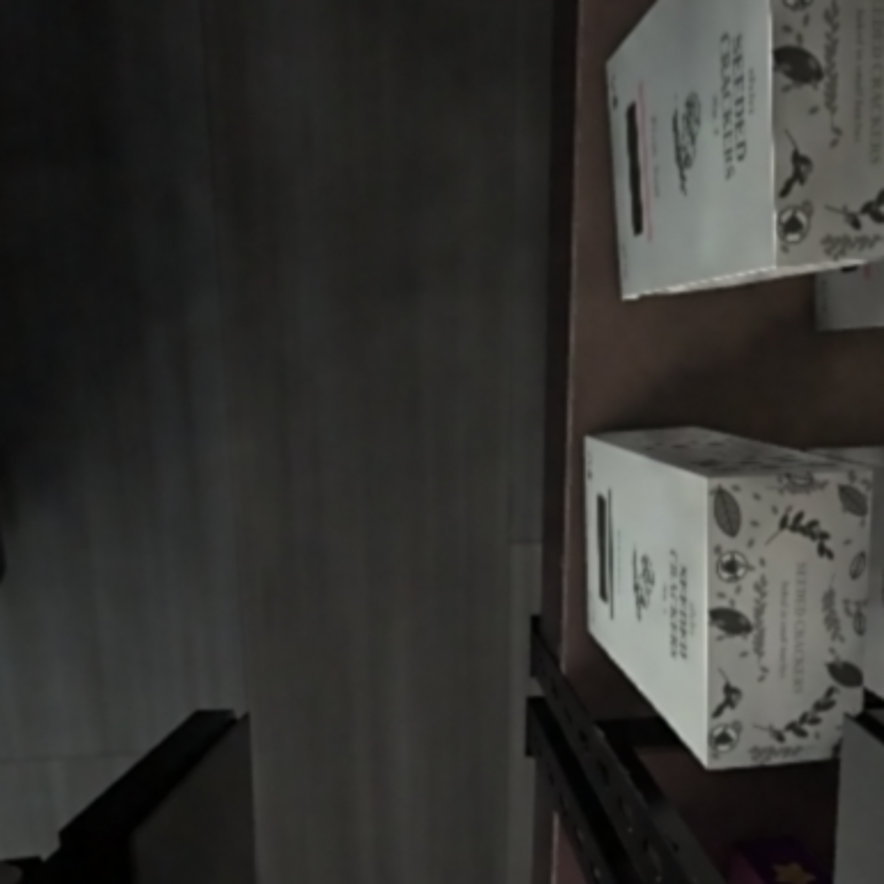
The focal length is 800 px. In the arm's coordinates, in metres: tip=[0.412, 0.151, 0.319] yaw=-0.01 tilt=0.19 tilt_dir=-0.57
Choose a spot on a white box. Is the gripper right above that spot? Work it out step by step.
White box: pixel (804, 106)
Spot straight below the gripper: (408, 460)
Error right in the picture ≈ 0.123 m
Error up in the picture ≈ 0.149 m
Picture right, in the arm's axes = (cos(yaw), sin(yaw)) = (cos(-0.01), sin(-0.01)) = (1.000, -0.010)
Picture up, in the arm's axes = (-sin(yaw), cos(yaw)) = (0.010, 1.000)
Move = error right · picture right + error up · picture up = 0.123 · (1.000, -0.010) + 0.149 · (0.010, 1.000) = (0.124, 0.148) m
New position = tip + move = (0.412, 0.151) + (0.124, 0.148) = (0.536, 0.299) m
Distance to move = √(0.124² + 0.148²) = 0.193 m
Lined up (within 0.02 m)? 0.193 ≥ 0.02, so no
